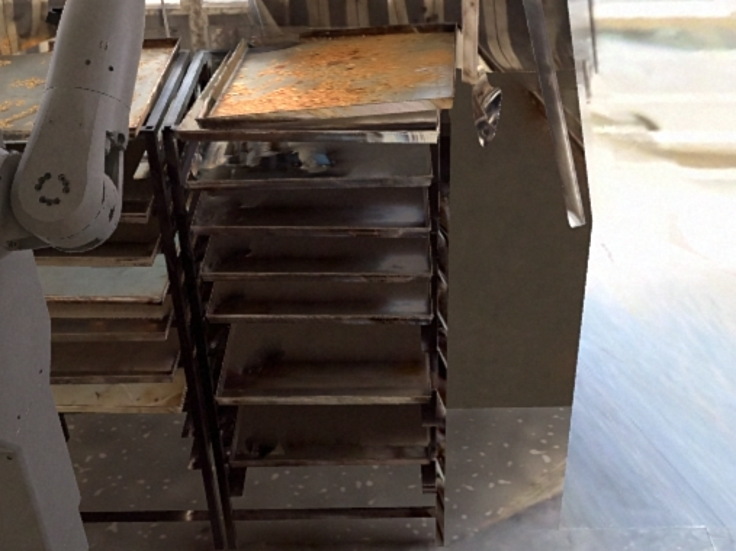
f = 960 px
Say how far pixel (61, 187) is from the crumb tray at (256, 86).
0.71 m.
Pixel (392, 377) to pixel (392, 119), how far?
0.63 m.
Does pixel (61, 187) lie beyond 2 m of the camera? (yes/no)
No.
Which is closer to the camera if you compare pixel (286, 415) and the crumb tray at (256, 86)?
The crumb tray at (256, 86).
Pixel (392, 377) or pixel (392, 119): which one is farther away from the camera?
Pixel (392, 377).
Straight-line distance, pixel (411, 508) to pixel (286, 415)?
0.37 m.
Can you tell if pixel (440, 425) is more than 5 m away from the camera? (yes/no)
No.
